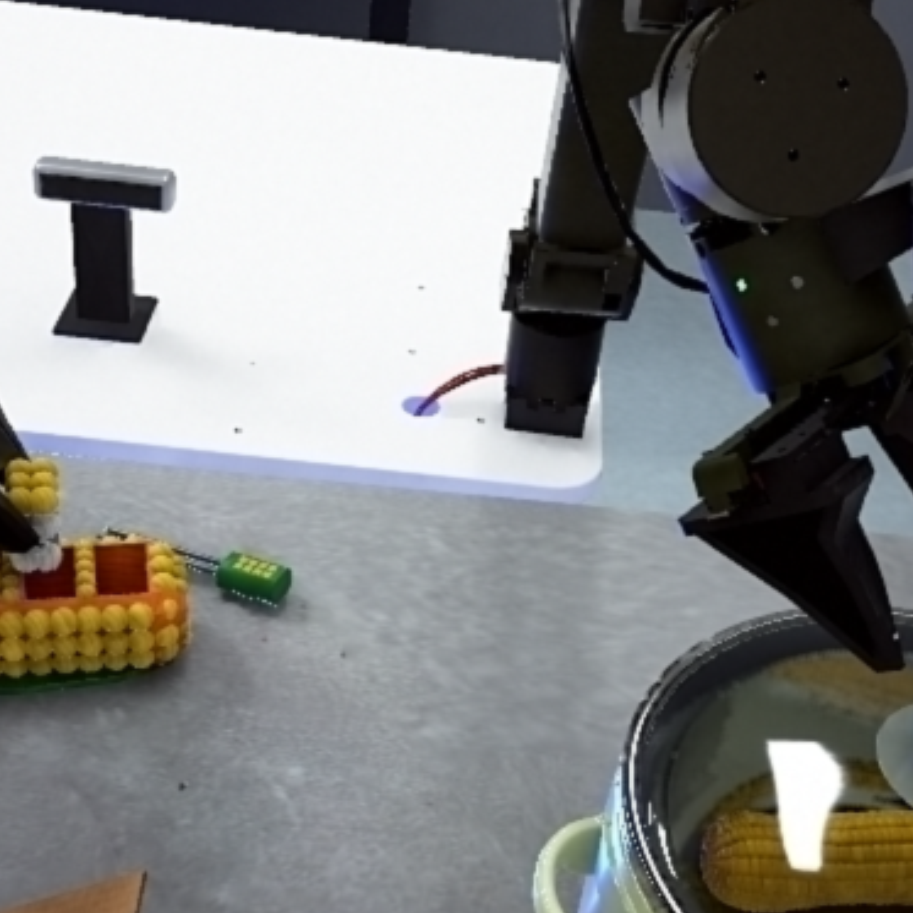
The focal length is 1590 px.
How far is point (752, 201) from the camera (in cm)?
44.1
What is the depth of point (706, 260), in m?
0.52
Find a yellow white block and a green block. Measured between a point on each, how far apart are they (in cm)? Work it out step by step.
Yellow white block: pixel (40, 495), depth: about 74.6 cm
Green block: pixel (250, 571), depth: about 86.0 cm
Difference across the image: about 9.2 cm
Depth difference = 86.0 - 74.6 = 11.4 cm
Total distance = sqrt(difference across the image^2 + depth difference^2) = sqrt(9.2^2 + 11.4^2) = 14.6 cm
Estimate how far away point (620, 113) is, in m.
0.83
